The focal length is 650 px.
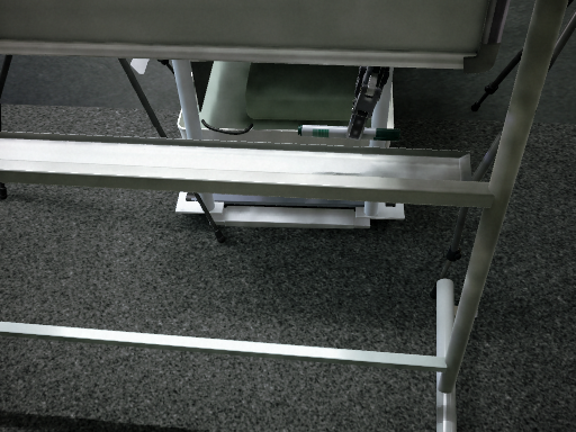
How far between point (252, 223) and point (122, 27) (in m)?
1.020

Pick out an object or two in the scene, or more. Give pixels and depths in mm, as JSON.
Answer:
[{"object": "green capped marker", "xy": [342, 134], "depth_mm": 914}]

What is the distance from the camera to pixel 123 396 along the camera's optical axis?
1.450 metres

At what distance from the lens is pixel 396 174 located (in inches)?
36.92

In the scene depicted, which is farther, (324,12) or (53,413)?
(53,413)

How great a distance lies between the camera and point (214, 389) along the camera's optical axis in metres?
1.449

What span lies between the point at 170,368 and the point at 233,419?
19.7 centimetres

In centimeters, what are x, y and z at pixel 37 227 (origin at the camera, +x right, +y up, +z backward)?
(-69.5, -3.3, -180.1)

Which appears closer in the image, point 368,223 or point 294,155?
point 294,155

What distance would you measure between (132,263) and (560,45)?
44.58 inches

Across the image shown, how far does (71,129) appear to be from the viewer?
207.4cm

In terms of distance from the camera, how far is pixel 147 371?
1.488 metres

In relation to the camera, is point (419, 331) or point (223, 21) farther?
point (419, 331)

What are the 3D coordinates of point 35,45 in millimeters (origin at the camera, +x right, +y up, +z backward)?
(-309, 209, -794)

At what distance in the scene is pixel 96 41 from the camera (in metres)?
0.786

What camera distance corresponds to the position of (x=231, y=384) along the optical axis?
1.456 meters

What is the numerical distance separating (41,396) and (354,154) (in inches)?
37.78

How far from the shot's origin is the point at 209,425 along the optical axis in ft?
4.574
